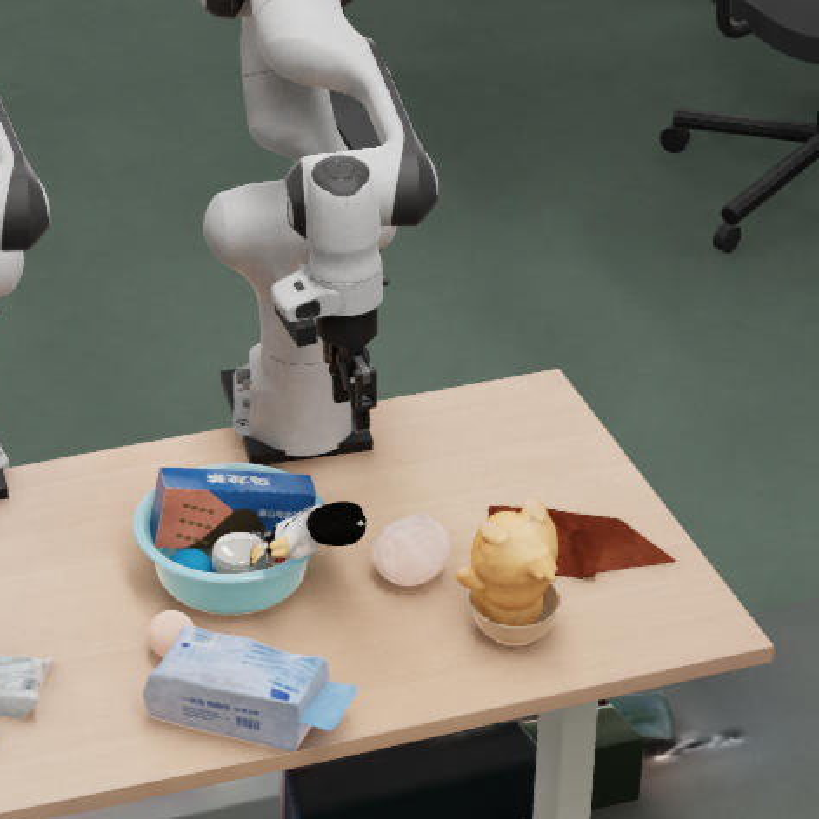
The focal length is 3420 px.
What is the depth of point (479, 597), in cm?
429.9
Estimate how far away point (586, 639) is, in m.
4.332
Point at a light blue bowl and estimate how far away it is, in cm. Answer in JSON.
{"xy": [207, 597], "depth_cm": 434.2}
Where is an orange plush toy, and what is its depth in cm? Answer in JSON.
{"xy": [522, 538], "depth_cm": 421.7}
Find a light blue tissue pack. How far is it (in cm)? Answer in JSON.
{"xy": [258, 673], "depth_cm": 414.3}
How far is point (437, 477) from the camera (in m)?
4.607
